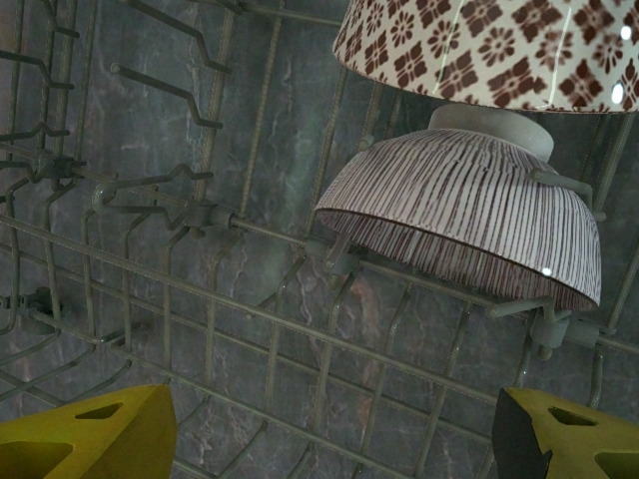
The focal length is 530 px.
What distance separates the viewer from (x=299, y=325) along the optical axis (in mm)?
232

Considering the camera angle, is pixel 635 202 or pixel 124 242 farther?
pixel 124 242

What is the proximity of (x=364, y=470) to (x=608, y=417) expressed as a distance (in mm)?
271

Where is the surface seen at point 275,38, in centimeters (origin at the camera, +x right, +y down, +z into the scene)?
(-2.2, -9.9, 26.3)

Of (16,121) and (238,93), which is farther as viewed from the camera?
(16,121)

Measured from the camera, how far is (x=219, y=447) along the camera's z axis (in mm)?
361

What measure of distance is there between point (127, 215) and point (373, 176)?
233 mm

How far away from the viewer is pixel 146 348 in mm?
371

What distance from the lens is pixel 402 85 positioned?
150 mm

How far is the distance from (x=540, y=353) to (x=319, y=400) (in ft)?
0.368

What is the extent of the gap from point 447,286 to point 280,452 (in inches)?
6.75

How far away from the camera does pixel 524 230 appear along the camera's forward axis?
0.161 meters

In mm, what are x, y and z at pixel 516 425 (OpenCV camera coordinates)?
(30, 28, 81)

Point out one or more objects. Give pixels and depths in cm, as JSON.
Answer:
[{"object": "grey wire dish rack", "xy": [344, 260], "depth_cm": 25.3}]

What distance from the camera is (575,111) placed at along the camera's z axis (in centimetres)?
14.0

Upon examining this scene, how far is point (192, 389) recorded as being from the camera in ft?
1.186

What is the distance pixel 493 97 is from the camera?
0.460 feet
